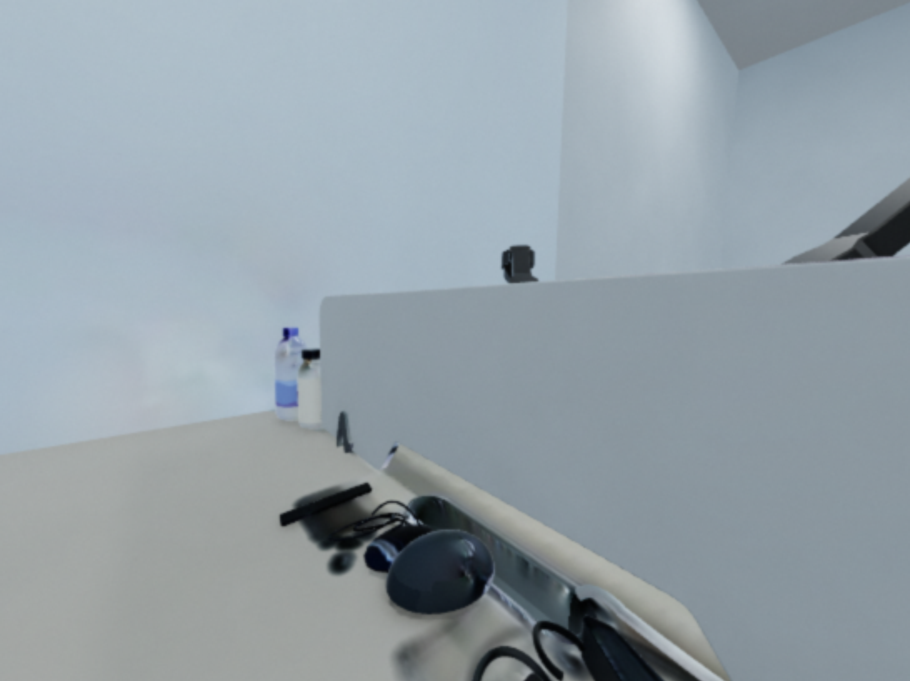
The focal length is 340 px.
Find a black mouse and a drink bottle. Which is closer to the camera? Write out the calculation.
Black mouse: pixel (422, 563), depth ≈ 26.9 cm
Drink bottle: pixel (314, 383), depth ≈ 64.3 cm
Comparison: 26.9 < 64.3
Answer: black mouse
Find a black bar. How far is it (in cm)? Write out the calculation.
Location: (312, 510)
Edges: (280, 520), (371, 487)
Size in pixels = sqrt((371 - 280)^2 + (520 - 487)^2) = 97 px
Physical size ≈ 11.3 cm
Distance = focal length * physical size / size in pixels = 340 * 11.3 / 97 = 39.6 cm
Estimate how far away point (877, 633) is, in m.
0.143
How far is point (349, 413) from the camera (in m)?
0.547
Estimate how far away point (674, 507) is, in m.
0.198
